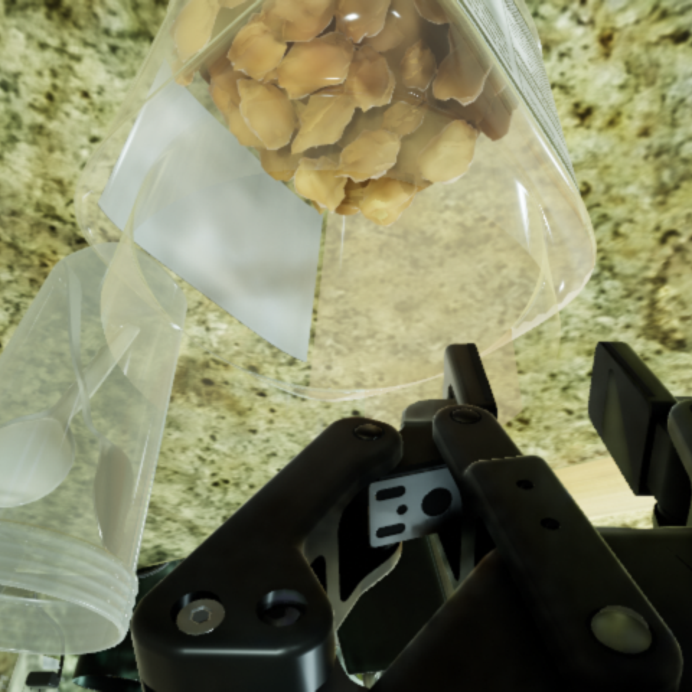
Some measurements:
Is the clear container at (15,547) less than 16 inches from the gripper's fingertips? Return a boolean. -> True
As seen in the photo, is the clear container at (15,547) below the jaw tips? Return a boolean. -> True.
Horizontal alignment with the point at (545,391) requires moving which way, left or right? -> For the point at (545,391), it's right.
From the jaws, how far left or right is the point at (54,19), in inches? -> Should be 6.8 inches to the left.
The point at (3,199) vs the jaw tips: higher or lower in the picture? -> In the picture, the point at (3,199) appears higher than the jaw tips.
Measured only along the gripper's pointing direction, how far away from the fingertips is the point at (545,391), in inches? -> Roughly 10.2 inches.
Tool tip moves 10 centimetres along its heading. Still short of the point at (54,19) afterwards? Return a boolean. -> True
